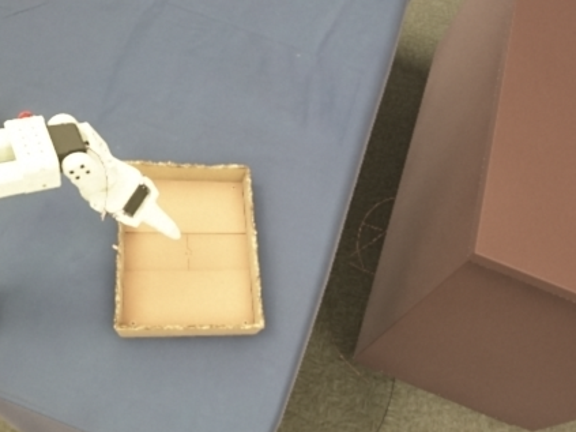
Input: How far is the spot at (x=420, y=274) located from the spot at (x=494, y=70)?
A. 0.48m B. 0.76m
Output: A
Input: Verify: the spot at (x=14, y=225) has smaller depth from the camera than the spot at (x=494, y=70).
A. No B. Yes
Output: B
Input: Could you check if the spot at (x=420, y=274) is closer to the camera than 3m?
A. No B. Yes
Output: B
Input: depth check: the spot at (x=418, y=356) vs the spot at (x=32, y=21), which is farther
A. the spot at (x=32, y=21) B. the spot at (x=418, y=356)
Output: B
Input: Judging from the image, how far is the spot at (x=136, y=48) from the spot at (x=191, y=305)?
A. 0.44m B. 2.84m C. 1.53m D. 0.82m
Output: A
